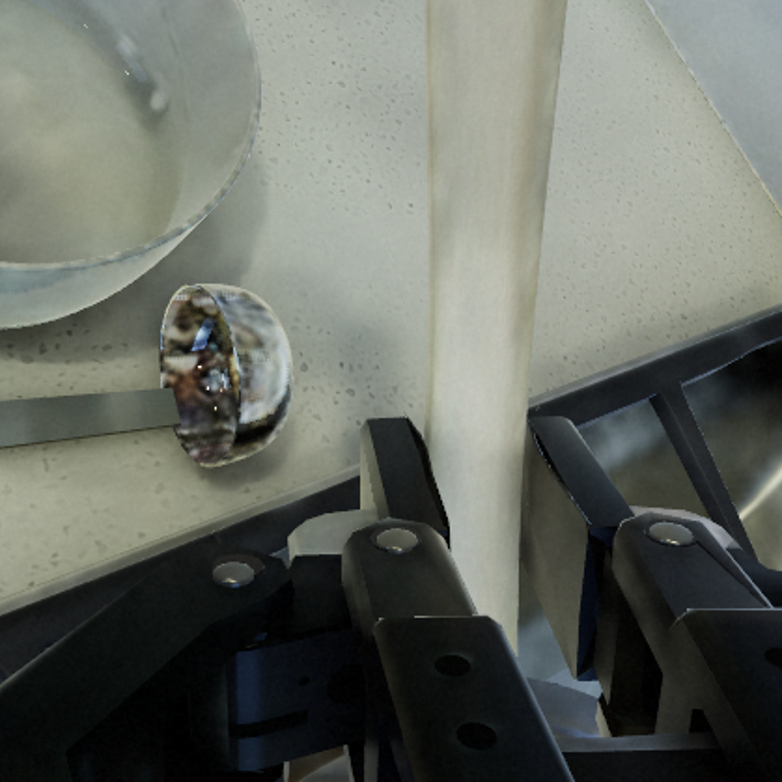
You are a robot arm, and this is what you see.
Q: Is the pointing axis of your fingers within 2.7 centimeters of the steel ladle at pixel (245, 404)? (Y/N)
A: N
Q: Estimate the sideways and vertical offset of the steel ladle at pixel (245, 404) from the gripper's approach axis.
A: 3.5 centimeters left, 4.8 centimeters down
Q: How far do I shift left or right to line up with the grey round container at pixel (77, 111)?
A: 9.7 centimeters left
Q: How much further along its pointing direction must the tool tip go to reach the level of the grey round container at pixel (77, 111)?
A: About 26.6 centimeters
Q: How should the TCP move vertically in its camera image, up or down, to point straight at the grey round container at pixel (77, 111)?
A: Up
